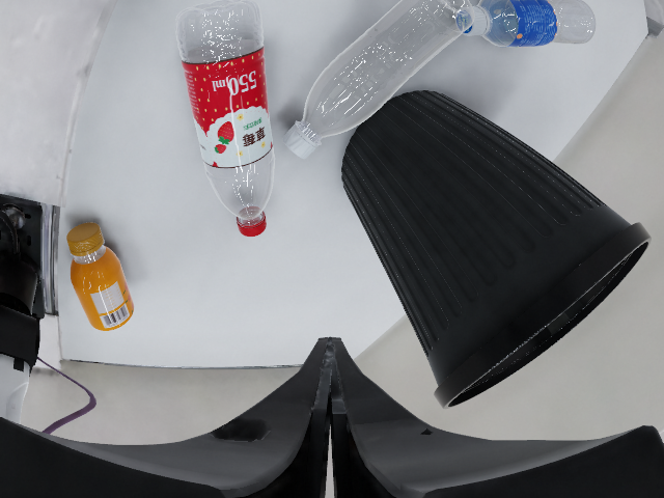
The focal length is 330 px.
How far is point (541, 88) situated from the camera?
15.39 inches

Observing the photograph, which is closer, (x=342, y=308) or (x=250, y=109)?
(x=250, y=109)

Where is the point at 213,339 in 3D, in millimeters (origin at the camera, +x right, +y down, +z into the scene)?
(-209, 160, 545)

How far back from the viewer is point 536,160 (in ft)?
0.742

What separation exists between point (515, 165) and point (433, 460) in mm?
247

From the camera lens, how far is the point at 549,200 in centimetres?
19.2

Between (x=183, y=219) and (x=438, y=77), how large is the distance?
1.083 ft

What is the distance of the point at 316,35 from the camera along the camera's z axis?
25.4 centimetres

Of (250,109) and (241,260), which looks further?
(241,260)

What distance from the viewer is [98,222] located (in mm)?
298

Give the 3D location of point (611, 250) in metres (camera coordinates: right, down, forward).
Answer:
(0.166, 0.001, 0.149)

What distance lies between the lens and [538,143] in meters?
0.486

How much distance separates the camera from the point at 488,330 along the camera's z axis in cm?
18.5

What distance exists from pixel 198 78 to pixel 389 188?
181 mm

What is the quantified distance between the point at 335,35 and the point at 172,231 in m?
0.271

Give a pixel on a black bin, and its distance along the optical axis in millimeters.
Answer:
(411, 177), 268 millimeters

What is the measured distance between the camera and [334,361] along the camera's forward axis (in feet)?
0.300

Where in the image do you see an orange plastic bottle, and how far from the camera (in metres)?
(108,292), 0.297 metres

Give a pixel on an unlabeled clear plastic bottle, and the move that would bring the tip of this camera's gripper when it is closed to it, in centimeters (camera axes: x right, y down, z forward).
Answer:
(326, 106), offset (-0.4, -14.9, 14.1)
